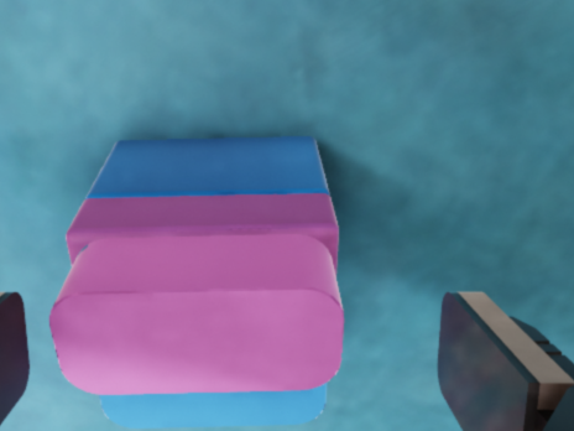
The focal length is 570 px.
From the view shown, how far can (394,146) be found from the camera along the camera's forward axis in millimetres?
187

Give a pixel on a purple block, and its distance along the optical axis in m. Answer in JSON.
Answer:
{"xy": [224, 309], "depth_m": 0.118}

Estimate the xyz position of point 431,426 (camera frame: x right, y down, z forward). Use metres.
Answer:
(0.063, 0.092, 0.255)

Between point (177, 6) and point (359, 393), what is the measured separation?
169 millimetres

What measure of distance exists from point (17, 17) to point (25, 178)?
5.3 centimetres

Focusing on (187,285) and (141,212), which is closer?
(187,285)

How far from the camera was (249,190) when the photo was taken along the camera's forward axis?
0.150m

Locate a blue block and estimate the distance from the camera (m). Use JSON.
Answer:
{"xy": [205, 166], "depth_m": 0.163}

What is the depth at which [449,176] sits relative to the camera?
19.4cm

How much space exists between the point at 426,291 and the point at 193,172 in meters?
0.106

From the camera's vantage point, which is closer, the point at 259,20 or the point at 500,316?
the point at 500,316

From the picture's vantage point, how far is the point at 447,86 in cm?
17.8

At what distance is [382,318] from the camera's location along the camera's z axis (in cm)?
22.3

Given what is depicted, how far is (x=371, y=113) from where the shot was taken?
0.594 ft

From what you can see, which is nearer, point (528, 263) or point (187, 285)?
point (187, 285)

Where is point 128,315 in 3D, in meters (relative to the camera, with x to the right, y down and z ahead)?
(-0.033, 0.021, 0.117)

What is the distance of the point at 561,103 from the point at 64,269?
17.8cm

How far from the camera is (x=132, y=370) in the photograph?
0.125 meters

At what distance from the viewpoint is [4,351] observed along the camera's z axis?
10.5 cm
